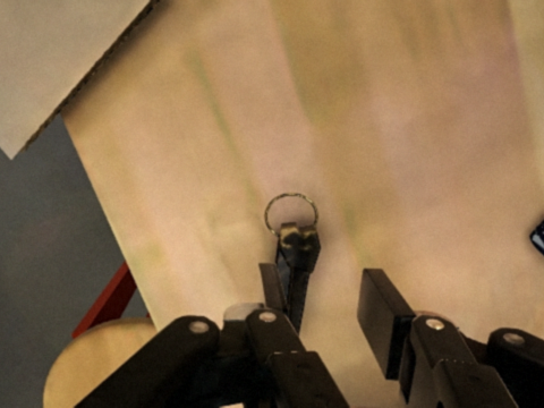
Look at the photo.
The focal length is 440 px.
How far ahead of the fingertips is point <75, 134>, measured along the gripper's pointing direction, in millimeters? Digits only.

38

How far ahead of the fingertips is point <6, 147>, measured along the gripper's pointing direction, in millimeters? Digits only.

26

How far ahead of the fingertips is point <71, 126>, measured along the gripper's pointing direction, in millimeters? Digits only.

38

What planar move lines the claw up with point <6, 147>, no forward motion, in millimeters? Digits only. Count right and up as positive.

[-123, 49]

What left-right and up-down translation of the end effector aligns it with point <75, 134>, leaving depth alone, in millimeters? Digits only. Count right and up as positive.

[-99, 53]

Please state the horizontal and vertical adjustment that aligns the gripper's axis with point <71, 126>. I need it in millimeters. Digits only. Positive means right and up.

[-100, 57]

